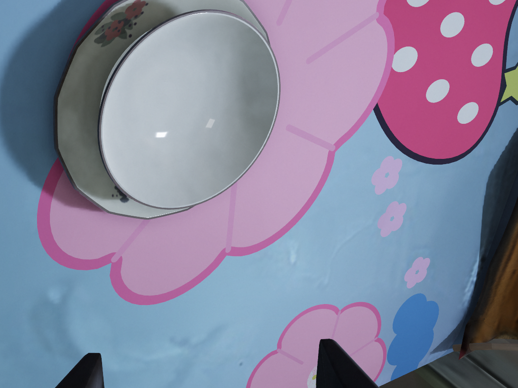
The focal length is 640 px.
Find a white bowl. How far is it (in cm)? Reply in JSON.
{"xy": [185, 98], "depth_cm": 30.4}
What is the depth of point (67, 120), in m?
0.272
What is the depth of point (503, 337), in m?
0.632
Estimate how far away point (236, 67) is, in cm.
29.9
